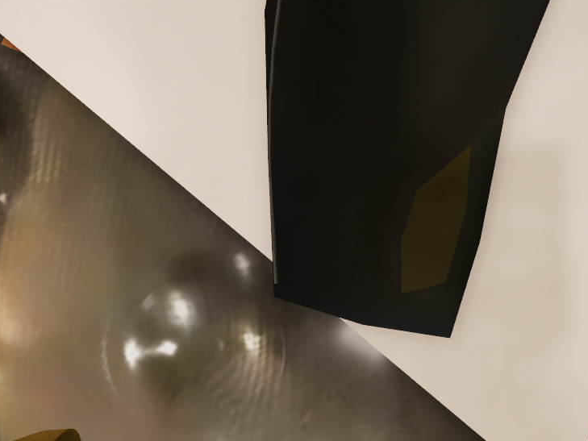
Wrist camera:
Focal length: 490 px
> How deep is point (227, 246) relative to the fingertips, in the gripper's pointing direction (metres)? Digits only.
0.100
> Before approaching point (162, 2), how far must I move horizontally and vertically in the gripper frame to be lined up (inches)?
left 2.2; up 3.0
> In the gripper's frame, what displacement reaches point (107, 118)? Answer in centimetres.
left 7.5; up 3.9; forward 10.2
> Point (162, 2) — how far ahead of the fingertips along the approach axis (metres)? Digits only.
0.113
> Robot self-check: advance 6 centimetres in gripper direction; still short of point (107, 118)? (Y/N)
Y
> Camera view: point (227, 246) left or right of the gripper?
left
